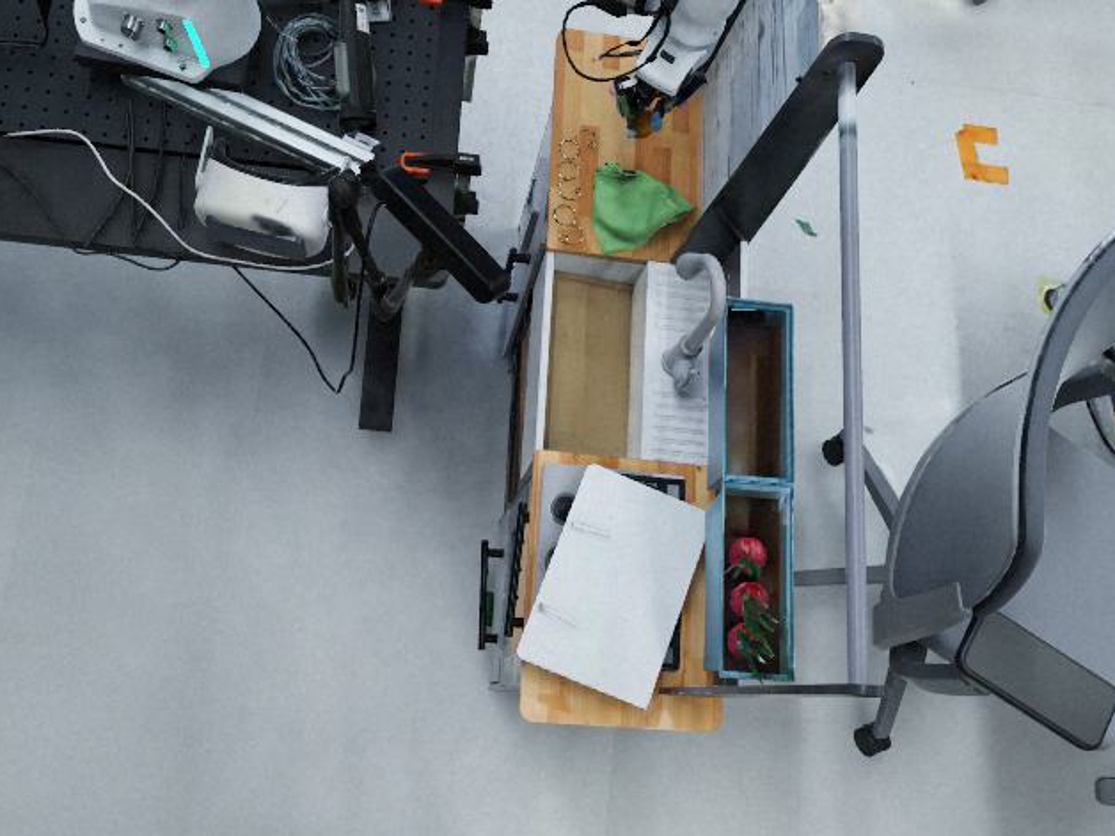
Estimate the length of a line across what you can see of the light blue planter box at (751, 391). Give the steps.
Real span ~ 25.3 cm
Endpoints: (751, 300), (751, 481)
Span in pixels = 481 - 300 = 181 px
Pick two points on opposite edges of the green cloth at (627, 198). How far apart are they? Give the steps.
Real span ~ 13.4 cm
Endpoints: (605, 165), (651, 235)
Span in pixels = sqrt((651 - 605)**2 + (235 - 165)**2) = 84 px
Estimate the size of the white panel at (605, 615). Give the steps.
Real span ~ 29.7 cm
Endpoints: (579, 683), (653, 490)
Span in pixels = sqrt((653 - 579)**2 + (683 - 490)**2) = 207 px
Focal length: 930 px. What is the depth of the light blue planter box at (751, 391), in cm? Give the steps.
Depth = focal length * real span / span in pixels = 930 * 25.3 / 181 = 130.0 cm
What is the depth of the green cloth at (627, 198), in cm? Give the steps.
Depth = focal length * real span / span in pixels = 930 * 13.4 / 84 = 148.4 cm
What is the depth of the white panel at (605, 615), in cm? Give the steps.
Depth = focal length * real span / span in pixels = 930 * 29.7 / 207 = 133.4 cm
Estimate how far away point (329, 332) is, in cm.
196.9
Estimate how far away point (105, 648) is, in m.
1.779
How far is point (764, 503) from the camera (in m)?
1.278
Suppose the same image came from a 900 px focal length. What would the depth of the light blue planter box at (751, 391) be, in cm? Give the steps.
Depth = focal length * real span / span in pixels = 900 * 25.3 / 181 = 125.8 cm
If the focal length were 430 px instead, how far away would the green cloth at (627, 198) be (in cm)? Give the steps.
Depth = focal length * real span / span in pixels = 430 * 13.4 / 84 = 68.6 cm
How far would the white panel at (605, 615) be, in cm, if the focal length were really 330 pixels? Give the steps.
Depth = focal length * real span / span in pixels = 330 * 29.7 / 207 = 47.3 cm
